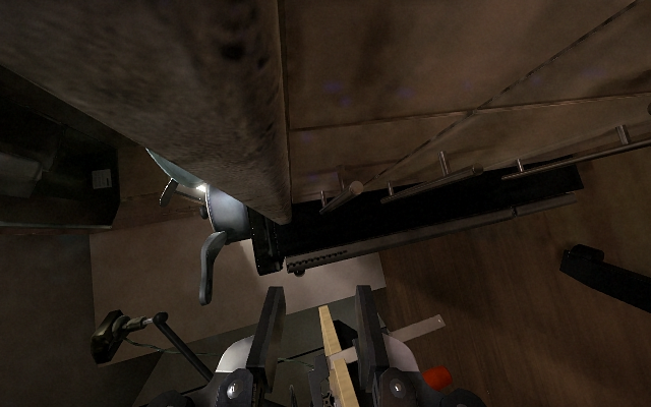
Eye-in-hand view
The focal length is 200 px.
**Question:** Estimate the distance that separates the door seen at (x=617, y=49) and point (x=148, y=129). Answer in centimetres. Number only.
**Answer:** 19.7

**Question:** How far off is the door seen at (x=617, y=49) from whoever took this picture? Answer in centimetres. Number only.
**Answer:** 9.8

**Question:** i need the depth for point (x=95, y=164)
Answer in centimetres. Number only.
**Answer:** 102.6

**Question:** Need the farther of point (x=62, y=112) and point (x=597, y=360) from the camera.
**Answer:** point (x=62, y=112)

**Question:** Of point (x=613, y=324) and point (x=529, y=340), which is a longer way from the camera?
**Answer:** point (x=529, y=340)

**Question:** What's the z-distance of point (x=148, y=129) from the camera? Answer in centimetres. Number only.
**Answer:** 3.0

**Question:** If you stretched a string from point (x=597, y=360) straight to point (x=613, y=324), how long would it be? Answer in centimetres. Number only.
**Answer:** 14.8

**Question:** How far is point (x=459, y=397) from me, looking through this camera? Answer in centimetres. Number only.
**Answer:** 6.3

